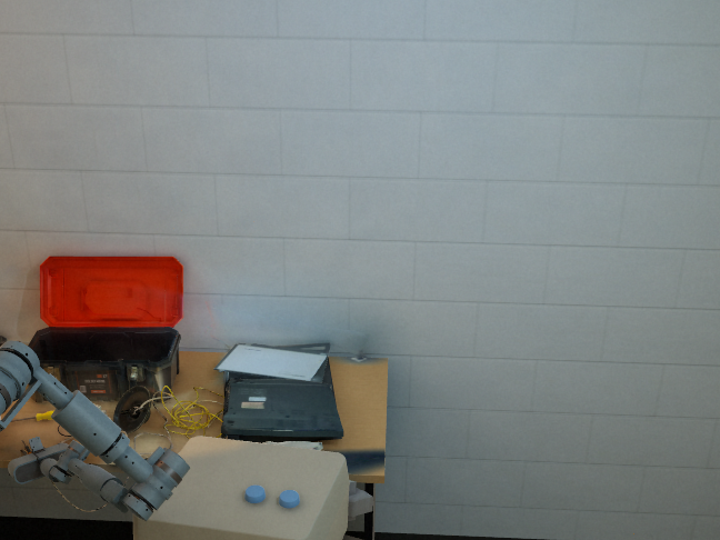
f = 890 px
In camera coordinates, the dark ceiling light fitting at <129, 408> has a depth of two hundred forty-nine centimetres.
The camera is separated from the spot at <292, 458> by two hundred fifteen centimetres.
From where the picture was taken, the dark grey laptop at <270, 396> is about two hundred forty-eight centimetres away.
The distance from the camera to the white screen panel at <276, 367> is two hundred sixty-seven centimetres.
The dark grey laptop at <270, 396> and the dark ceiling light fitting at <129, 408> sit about forty centimetres from each other.
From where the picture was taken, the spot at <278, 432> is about two hundred thirty-five centimetres away.
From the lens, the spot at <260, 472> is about two hundred ten centimetres away.
